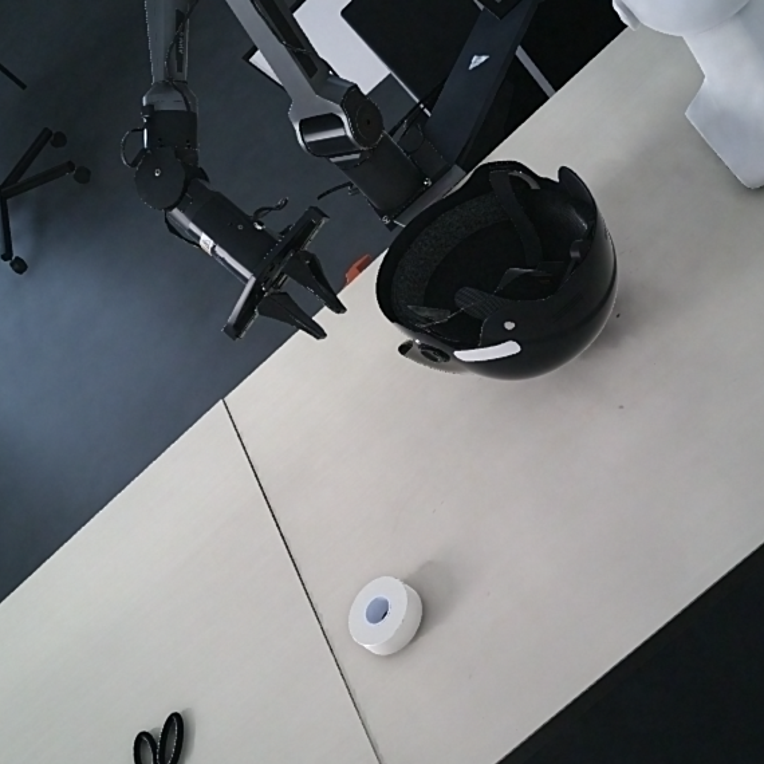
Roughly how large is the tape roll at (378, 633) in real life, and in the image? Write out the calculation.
Physical size ≈ 7.3 cm
Edges: (366, 648), (404, 583)
Apparent size = sqrt((404 - 366)^2 + (648 - 583)^2) = 75 px
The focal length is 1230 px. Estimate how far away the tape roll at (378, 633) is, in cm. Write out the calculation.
Depth = focal length * physical size / apparent size = 1230 * 7.3 / 75 = 119.7 cm
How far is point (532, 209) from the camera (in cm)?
129.3
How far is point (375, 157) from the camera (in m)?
1.503
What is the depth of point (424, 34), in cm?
208.8
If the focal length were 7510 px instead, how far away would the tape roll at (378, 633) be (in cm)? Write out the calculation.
Depth = focal length * physical size / apparent size = 7510 * 7.3 / 75 = 731.0 cm
